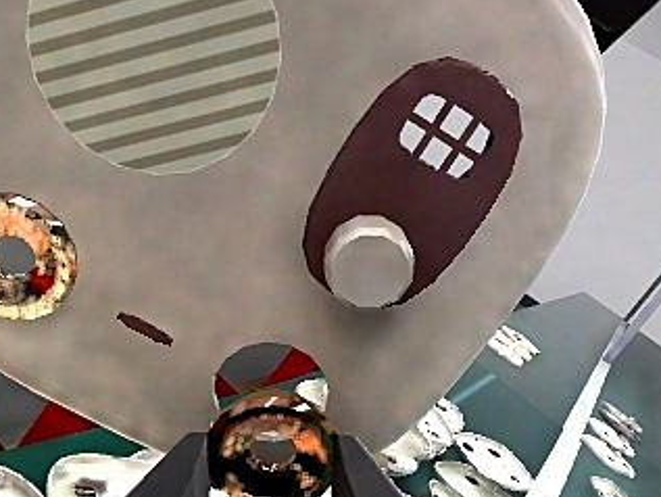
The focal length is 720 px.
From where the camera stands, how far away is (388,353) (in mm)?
121

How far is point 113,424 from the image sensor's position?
125mm

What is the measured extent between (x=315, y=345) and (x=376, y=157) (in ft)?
0.108

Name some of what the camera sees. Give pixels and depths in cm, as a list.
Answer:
- metallic eyelet [259,418]: 10.5 cm

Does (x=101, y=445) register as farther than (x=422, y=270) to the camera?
Yes

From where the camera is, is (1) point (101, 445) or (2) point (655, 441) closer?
(1) point (101, 445)

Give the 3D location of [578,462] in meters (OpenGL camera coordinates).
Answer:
(0.438, -0.380, -1.263)

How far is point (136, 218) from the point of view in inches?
4.40

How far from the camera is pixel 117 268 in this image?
114mm

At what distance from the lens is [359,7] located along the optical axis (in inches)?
4.06

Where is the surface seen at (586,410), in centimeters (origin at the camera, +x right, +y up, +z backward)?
(59.0, -37.5, -165.4)

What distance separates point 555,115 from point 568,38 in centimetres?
1.1

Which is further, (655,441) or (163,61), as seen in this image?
(655,441)

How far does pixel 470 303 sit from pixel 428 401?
20 mm

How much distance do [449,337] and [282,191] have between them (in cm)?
3.7

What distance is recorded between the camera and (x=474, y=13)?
10.4cm

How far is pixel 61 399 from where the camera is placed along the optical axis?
0.406 ft

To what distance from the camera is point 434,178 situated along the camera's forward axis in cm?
11.0
